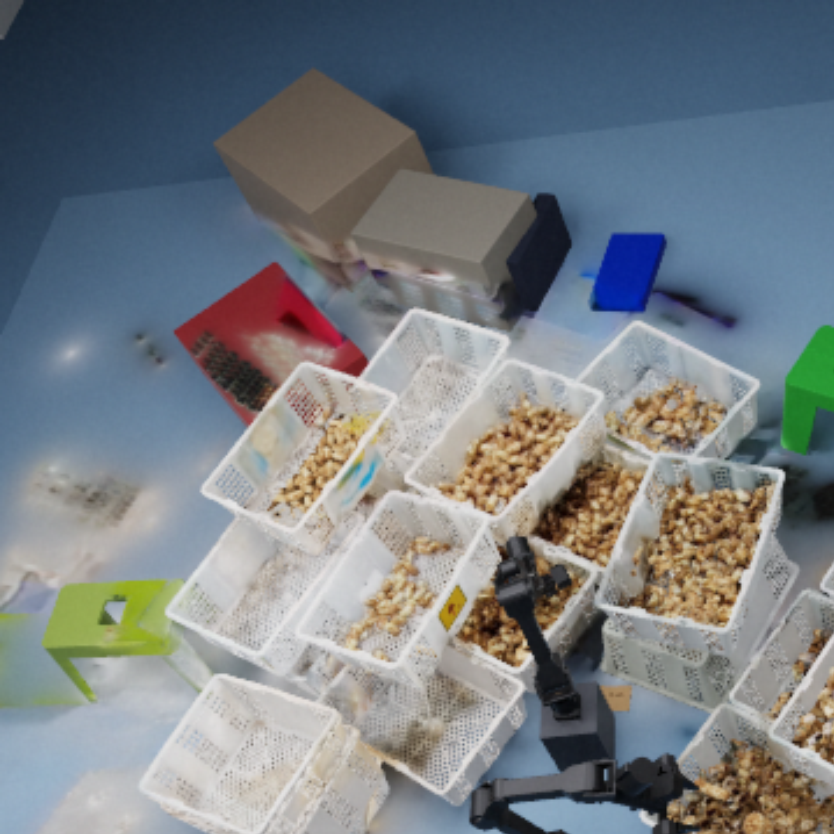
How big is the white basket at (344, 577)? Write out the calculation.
True size ≈ 48.5 cm
Edges: (354, 666), (453, 504)
Size in pixels = sqrt((453 - 354)^2 + (666 - 504)^2) = 190 px
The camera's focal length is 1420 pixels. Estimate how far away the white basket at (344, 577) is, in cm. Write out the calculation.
Distance = focal length * true size / size in pixels = 1420 * 48.5 / 190 = 362.5 cm
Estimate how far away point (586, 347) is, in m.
4.326
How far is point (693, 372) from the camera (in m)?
4.057
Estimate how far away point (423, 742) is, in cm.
370.0
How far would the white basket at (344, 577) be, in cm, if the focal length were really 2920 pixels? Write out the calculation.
Distance = focal length * true size / size in pixels = 2920 * 48.5 / 190 = 745.4 cm
